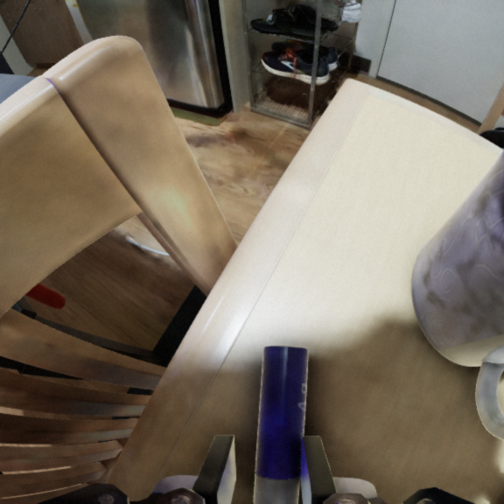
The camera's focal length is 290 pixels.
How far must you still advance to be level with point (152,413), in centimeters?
1.7 cm
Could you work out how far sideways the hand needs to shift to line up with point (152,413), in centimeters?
left 5.2 cm
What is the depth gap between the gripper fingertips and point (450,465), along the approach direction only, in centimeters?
0.5 cm
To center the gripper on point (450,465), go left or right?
right
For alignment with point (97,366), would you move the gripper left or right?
left
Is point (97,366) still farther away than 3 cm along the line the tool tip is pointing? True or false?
true
